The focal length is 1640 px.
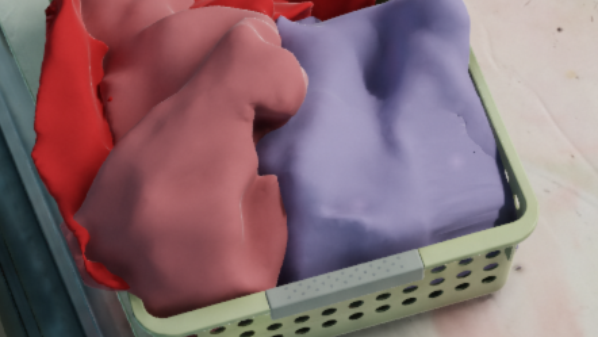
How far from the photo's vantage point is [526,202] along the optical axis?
0.830 meters

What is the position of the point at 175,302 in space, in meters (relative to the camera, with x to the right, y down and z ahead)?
(-0.061, 0.066, 0.807)

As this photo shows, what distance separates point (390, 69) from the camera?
0.883 meters

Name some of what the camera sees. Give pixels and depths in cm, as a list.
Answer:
- green plastic basket (374, 282): 81.2 cm

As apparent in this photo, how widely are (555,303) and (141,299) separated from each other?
0.756 feet

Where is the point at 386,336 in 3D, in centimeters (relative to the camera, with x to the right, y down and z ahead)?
(4.7, 9.0, 88.8)

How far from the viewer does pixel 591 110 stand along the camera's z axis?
3.143 feet

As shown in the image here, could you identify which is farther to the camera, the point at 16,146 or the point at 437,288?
the point at 16,146

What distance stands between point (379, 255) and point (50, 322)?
0.204m

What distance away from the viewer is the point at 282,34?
91.4 cm

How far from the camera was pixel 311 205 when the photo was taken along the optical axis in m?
0.821

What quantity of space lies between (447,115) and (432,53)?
33 millimetres

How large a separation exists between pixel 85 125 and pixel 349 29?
0.157m

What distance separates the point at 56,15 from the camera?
905mm

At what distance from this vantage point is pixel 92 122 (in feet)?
2.837

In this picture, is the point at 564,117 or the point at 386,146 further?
the point at 564,117

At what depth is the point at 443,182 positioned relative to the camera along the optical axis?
0.840m

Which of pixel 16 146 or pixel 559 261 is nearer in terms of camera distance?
pixel 559 261
